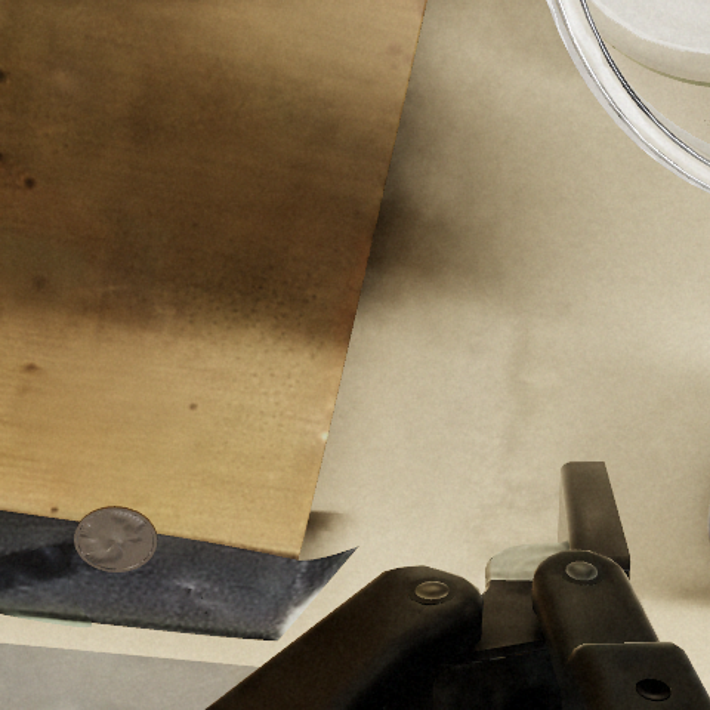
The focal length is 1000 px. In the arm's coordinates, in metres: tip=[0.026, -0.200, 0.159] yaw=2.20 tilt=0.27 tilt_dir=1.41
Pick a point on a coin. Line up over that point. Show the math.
Coin: at (136, 539)
Where the gripper would land: (555, 307)
Gap right in the picture ≈ -0.100 m
Gap up in the picture ≈ -0.044 m
Picture right, in the arm's axes = (cos(yaw), sin(yaw)) = (cos(2.20), sin(2.20)) = (-0.589, 0.808)
Picture up, in the arm's axes = (-sin(yaw), cos(yaw)) = (-0.808, -0.589)
Move = gap right × picture right + gap up × picture up = -0.100 × (-0.589, 0.808) + (-0.044) × (-0.808, -0.589) = (0.094, -0.055) m
New position = tip + move = (0.026, -0.200) + (0.094, -0.055) = (0.120, -0.255) m
Distance to move = √(0.094² + (-0.055)²) = 0.109 m
Lined up to begin with (within 0.02 m)? 0.109 ≥ 0.02, so no
